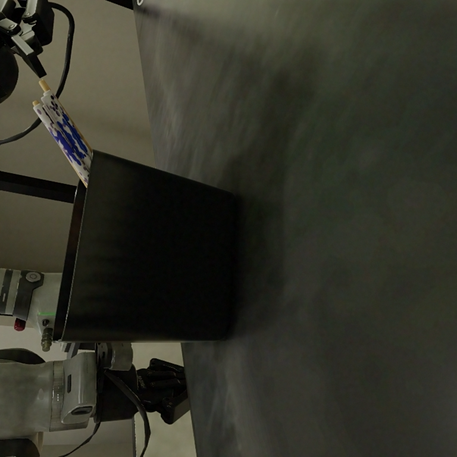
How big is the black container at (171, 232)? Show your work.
Real size ~ 13.4 cm
Opposite edges: (138, 342), (166, 172)
Size in pixels = sqrt((166 - 138)**2 + (342 - 172)**2) = 172 px
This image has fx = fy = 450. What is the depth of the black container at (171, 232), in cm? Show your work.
Distance = focal length * real size / size in pixels = 450 * 13.4 / 172 = 35.1 cm
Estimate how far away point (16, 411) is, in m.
0.535
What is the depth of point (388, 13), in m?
0.246
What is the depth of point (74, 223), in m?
0.424
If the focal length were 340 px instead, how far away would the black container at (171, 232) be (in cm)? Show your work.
Distance = focal length * real size / size in pixels = 340 * 13.4 / 172 = 26.5 cm
